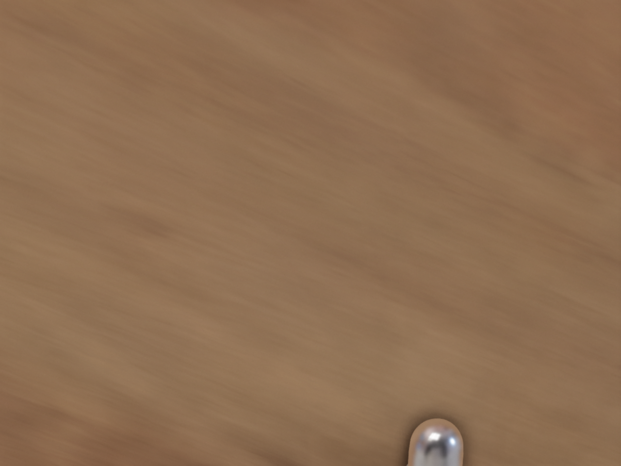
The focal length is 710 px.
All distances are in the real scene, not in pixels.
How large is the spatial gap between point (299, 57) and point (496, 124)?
1.75 inches

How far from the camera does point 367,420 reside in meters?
0.169

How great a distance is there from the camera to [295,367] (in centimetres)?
16.5

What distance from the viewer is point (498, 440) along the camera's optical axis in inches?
6.80

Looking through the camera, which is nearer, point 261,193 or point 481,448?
point 261,193

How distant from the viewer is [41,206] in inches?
5.95

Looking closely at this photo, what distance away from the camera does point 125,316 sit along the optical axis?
0.522 ft

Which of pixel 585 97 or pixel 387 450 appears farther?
pixel 387 450

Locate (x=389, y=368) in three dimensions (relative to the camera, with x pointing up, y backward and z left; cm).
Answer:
(-3.2, -16.6, -1.9)

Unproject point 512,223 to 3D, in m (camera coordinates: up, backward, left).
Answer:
(0.002, -0.157, -0.045)

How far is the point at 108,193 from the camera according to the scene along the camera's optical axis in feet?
0.496

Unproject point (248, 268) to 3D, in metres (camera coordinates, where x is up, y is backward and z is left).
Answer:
(-0.008, -0.157, 0.014)

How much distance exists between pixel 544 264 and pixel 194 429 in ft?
0.296

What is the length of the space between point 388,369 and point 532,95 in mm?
70

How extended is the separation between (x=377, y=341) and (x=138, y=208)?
62mm

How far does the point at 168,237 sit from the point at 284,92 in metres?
0.040

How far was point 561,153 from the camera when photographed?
154 millimetres

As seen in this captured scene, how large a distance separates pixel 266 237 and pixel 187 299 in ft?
0.076

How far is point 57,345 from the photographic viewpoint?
0.526 ft

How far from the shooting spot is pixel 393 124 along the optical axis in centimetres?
15.0
